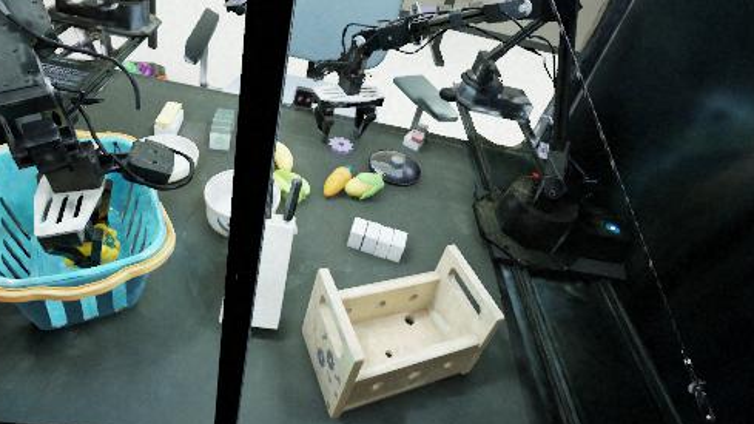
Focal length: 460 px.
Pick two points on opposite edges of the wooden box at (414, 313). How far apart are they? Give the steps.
Physical span ≈ 23.8 cm
Endpoints: (308, 350), (485, 289)
Span in pixels = √((485 − 308)² + (350 − 289)²) = 187 px
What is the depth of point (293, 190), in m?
0.594
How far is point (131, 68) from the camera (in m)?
1.331
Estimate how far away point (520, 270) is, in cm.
80.0
